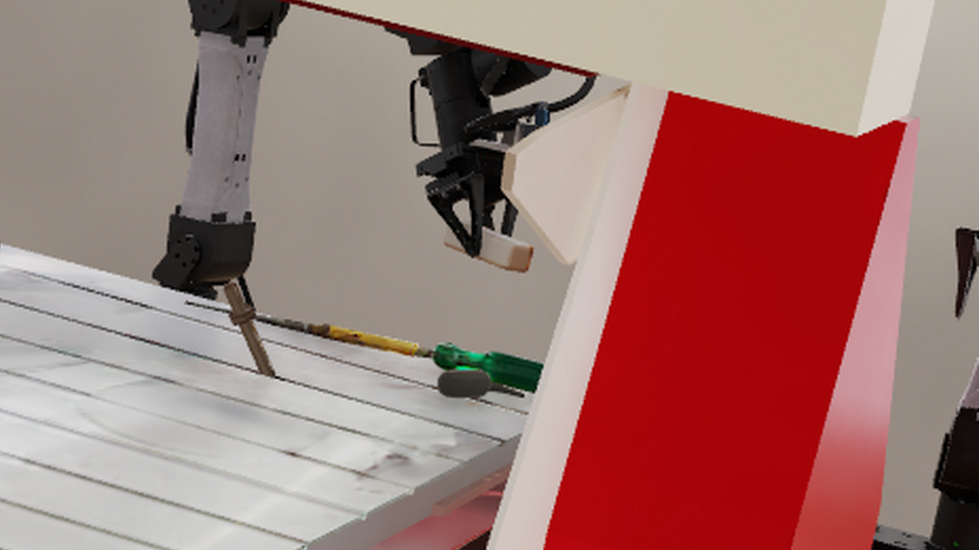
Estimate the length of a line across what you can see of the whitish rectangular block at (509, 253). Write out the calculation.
Physical span ≈ 5.0 cm
Edges: (482, 243), (530, 262)
Span in pixels = sqrt((530 - 482)^2 + (262 - 243)^2) = 52 px
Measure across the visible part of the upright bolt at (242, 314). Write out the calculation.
Physical span ≈ 8.9 cm
Edges: (231, 281), (262, 374)
Span in pixels = sqrt((262 - 231)^2 + (374 - 281)^2) = 98 px
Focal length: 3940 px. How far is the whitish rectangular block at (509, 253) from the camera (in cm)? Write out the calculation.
Depth = focal length * physical span / span in pixels = 3940 * 5.0 / 52 = 378.8 cm
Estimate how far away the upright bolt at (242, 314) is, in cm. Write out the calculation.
Depth = focal length * physical span / span in pixels = 3940 * 8.9 / 98 = 357.8 cm
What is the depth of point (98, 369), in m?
3.355
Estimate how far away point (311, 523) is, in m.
3.011
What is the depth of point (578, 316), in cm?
313.5
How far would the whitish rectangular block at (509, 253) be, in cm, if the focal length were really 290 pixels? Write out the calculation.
Depth = focal length * physical span / span in pixels = 290 * 5.0 / 52 = 27.9 cm
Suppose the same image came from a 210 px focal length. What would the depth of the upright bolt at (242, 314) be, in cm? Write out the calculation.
Depth = focal length * physical span / span in pixels = 210 * 8.9 / 98 = 19.1 cm
